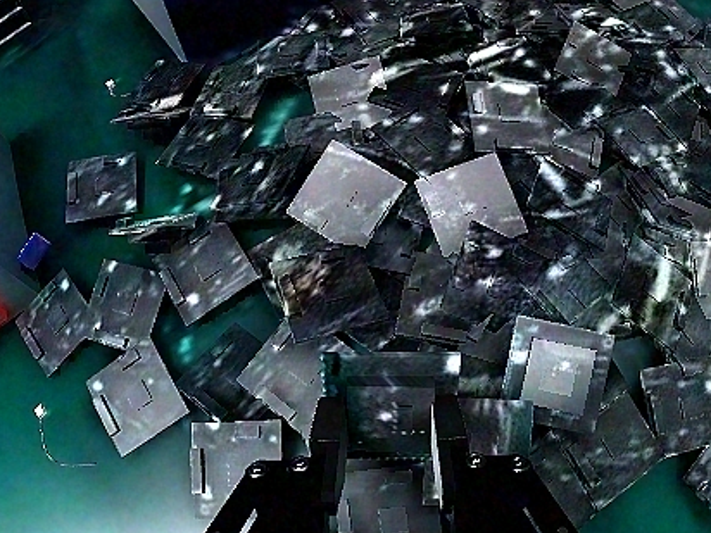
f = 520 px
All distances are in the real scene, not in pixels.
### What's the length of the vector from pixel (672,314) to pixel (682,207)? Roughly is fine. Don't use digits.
Six centimetres

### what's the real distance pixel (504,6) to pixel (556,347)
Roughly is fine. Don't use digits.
Twenty-two centimetres

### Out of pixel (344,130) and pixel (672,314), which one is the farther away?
Pixel (344,130)

